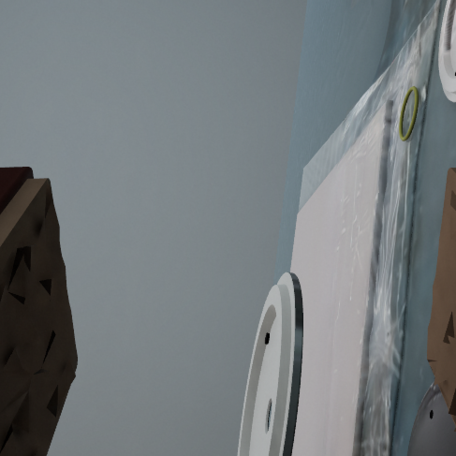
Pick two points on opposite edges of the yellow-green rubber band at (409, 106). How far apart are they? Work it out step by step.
Physical span ≈ 3.3 cm
Edges: (403, 141), (414, 86)
Span in the image = √((414 − 403)² + (141 − 86)²) = 56 px
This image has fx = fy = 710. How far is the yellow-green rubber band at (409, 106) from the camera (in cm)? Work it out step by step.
Depth = focal length × physical span / span in the image = 710 × 3.3 / 56 = 41.8 cm
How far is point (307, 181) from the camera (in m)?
0.82
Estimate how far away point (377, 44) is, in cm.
56.8
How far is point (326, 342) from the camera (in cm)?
56.3
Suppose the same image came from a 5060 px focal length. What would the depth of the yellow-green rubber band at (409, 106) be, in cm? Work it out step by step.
Depth = focal length × physical span / span in the image = 5060 × 3.3 / 56 = 298.2 cm
